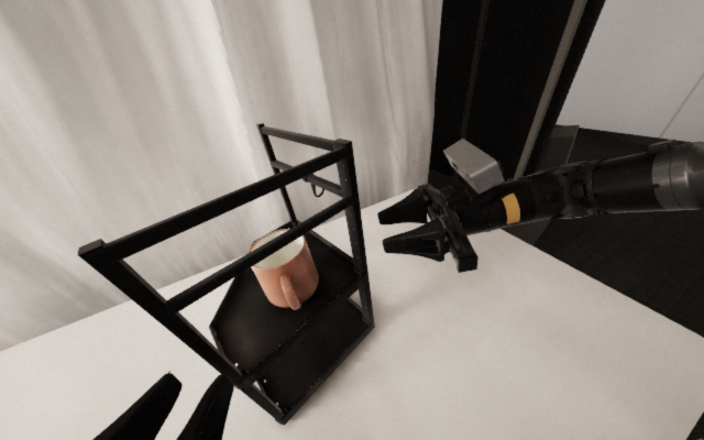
Need depth of the black rack at x=282, y=337 from the camera. In cm, please. Digits only.
=> 29.5
The spot at x=201, y=213 or the spot at x=396, y=238, farther from camera?
=> spot at x=396, y=238
Out of the spot at x=274, y=179 and the spot at x=209, y=377, which is closer in?
=> spot at x=274, y=179
Say the depth of the spot at x=328, y=237. In cm, please. Digits only.
=> 71.7
Can you tell me which is farther away, the spot at x=120, y=340 or the spot at x=499, y=378?
=> spot at x=120, y=340
How distant is the spot at x=120, y=340 from the black rack at x=282, y=337 in cm? Digits only.
=> 50.4
